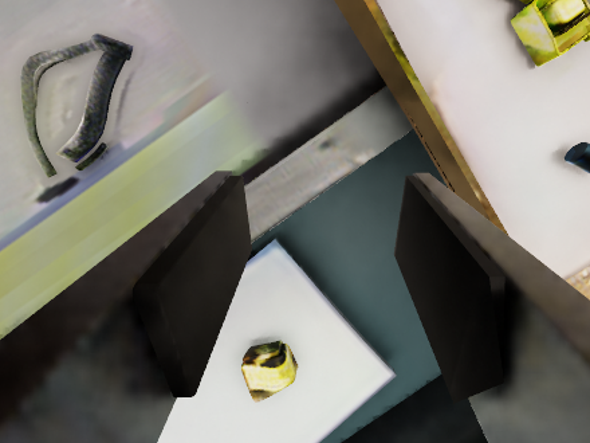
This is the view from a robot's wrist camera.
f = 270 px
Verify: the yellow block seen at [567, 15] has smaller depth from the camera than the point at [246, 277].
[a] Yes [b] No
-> [a]
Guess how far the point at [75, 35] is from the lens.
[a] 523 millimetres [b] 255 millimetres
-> [b]
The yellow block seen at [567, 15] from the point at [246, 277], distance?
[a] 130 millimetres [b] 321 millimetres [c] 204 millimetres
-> [c]
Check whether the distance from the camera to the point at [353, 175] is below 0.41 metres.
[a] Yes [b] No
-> [a]
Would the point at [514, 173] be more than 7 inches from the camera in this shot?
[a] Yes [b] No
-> [b]
